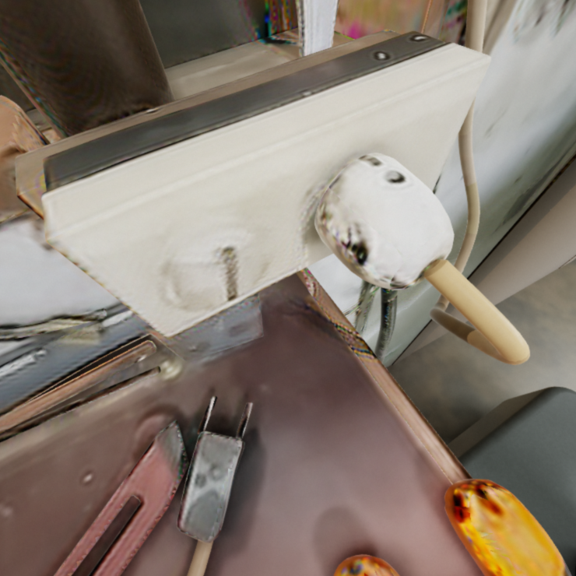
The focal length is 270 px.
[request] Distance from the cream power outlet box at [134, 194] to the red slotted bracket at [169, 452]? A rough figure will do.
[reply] 13 cm
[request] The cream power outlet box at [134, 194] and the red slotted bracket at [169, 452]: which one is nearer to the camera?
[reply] the cream power outlet box
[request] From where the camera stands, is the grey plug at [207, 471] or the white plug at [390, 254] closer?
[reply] the white plug
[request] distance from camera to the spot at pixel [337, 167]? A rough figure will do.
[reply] 9 cm
